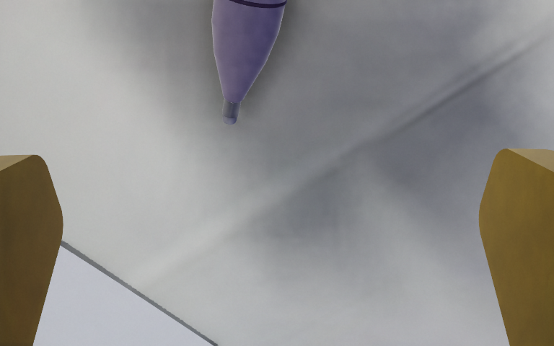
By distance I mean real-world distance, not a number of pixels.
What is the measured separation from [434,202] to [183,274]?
0.113 meters

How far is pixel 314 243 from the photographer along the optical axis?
0.772ft

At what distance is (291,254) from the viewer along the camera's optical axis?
0.238 m

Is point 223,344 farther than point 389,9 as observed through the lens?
Yes

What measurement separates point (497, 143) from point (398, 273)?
2.91 inches

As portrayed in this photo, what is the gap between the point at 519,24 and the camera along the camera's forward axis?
0.184 m

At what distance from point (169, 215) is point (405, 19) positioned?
11.9cm

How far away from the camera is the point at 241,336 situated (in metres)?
0.267

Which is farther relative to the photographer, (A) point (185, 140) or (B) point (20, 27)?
(A) point (185, 140)

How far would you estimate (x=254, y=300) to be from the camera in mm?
254

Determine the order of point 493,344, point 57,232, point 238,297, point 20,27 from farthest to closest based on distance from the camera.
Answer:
point 493,344 > point 238,297 > point 20,27 > point 57,232

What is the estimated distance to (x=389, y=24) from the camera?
0.183 m

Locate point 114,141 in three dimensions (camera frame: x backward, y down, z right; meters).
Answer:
(-0.205, -0.012, -0.061)

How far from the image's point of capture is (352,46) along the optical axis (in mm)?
187

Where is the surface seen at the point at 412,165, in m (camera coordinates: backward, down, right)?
(-0.215, -0.003, 0.053)

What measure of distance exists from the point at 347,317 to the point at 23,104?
0.555ft

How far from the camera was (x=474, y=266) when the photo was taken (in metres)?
0.245

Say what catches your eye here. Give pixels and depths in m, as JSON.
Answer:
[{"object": "light purple tapered cylinder", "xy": [237, 29], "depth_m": 0.161}]
